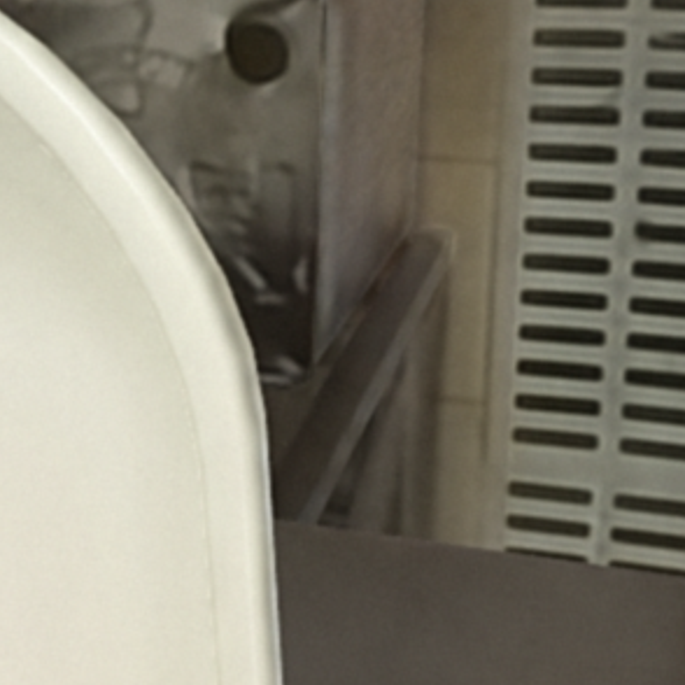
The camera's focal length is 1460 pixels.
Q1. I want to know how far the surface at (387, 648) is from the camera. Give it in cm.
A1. 58.4

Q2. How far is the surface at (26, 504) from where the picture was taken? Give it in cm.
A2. 15.2

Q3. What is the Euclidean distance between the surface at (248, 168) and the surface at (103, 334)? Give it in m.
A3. 0.694

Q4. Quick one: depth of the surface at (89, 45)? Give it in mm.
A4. 821

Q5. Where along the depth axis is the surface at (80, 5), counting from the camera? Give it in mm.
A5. 815

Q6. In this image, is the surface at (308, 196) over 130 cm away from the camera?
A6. no

